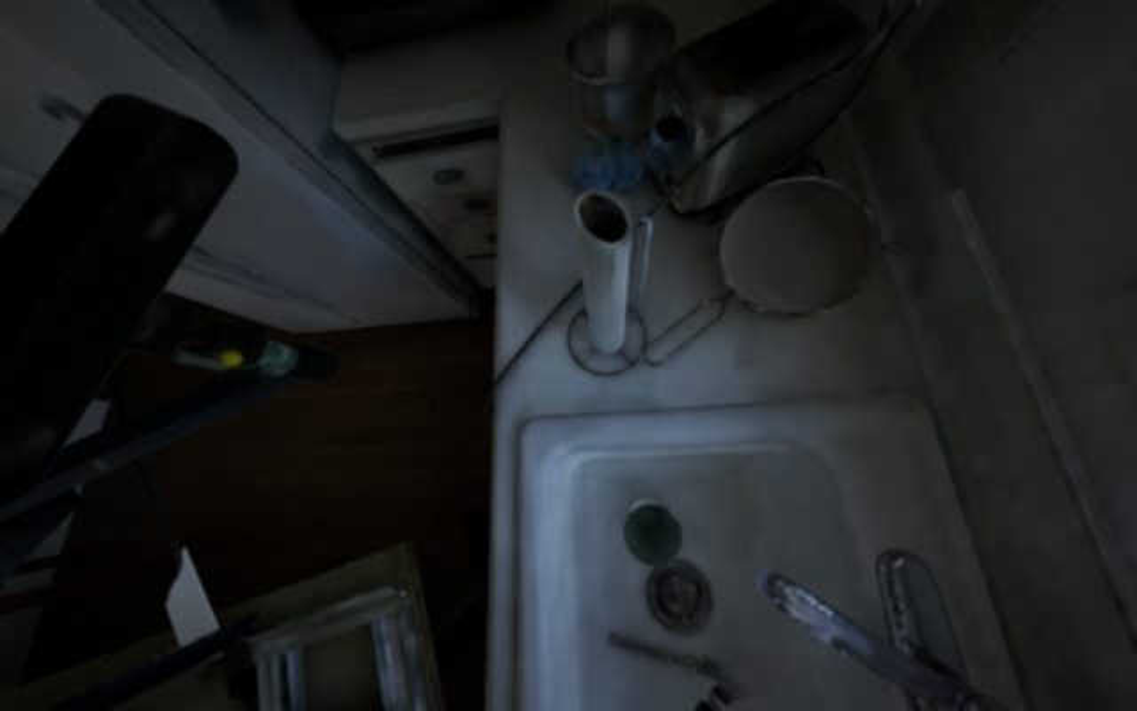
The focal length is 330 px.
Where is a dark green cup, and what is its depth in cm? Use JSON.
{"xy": [647, 539], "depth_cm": 58.0}
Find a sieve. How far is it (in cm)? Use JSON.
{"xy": [825, 249], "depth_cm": 48.8}
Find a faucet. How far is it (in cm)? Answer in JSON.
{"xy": [811, 617], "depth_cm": 27.7}
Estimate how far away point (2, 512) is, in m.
0.209
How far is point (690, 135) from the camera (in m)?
0.425
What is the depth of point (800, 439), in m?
0.442
